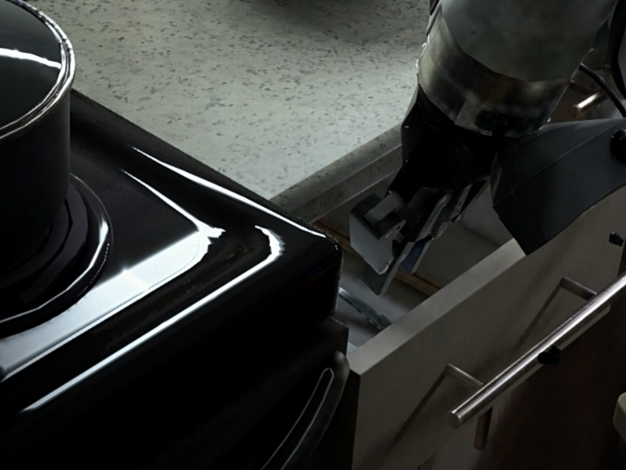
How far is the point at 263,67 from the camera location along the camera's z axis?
1121 millimetres

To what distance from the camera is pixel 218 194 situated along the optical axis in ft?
2.96

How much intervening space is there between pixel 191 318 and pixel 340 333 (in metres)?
0.12

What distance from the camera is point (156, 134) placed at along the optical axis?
1042 millimetres

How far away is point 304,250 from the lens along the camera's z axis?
0.86 metres

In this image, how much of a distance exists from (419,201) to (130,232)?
19.4 centimetres

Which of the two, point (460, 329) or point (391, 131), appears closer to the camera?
point (460, 329)

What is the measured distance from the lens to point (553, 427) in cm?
164.6

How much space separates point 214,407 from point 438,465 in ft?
2.13

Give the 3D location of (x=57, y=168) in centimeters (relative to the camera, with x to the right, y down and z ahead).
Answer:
(-13.5, -3.5, 82.8)

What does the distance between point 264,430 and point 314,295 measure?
0.08m

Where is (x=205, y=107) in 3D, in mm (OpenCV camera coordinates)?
(-74, -87, 1073)

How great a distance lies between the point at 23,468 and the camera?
726 millimetres

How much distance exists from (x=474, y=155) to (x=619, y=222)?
0.752 feet

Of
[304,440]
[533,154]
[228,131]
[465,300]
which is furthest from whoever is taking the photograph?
[228,131]

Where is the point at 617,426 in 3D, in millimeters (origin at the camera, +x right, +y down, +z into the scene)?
(183, 115, 932)

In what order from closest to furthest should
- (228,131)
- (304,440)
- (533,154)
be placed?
(304,440), (533,154), (228,131)

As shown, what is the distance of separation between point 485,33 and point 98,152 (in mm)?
245

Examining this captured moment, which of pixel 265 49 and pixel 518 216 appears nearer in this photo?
pixel 518 216

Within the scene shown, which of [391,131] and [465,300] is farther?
[391,131]

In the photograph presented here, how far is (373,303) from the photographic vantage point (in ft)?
3.67

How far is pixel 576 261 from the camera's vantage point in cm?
109.0

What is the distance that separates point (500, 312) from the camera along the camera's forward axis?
1027 mm
